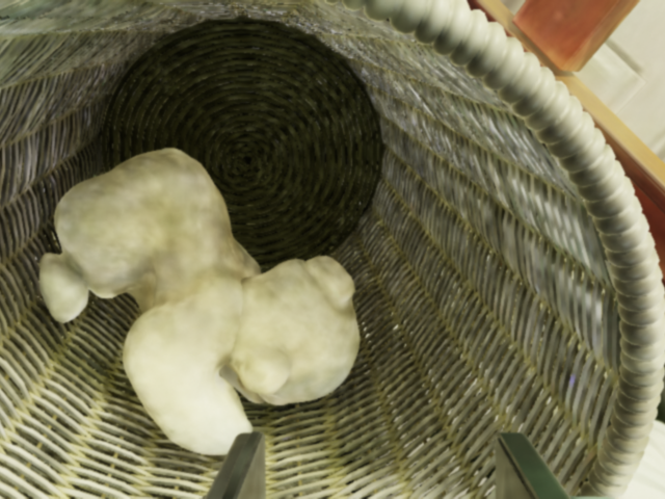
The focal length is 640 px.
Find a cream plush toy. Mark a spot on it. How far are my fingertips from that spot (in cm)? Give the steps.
Where the fingertips would meet: pixel (380, 469), depth: about 14.7 cm
Cream plush toy: pixel (204, 281), depth: about 30.6 cm
Forward = object depth - fingertip depth = 30.6 - 14.7 = 15.9 cm
Right of the fingertips: about -7.8 cm
Down from the fingertips: about -3.6 cm
Total distance = sqrt(forward^2 + right^2 + down^2) = sqrt(15.9^2 + (-7.8)^2 + (-3.6)^2) = 18.1 cm
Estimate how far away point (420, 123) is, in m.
0.315
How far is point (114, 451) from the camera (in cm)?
32.1
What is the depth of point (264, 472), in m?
0.143
